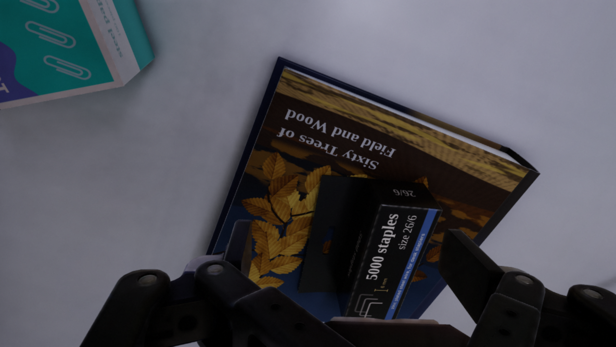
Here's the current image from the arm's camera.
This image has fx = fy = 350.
**I need to know if point 615,78 is closer than 40 centimeters to the camera.**
yes

**I need to know if point 161,0 is closer than 10 centimeters to the camera.**
no

**I need to know if point 575,322 is closer than 5.8 centimeters to the camera.**
no

**I need to know if point 590,314 is closer than 7 centimeters to the camera.**
no

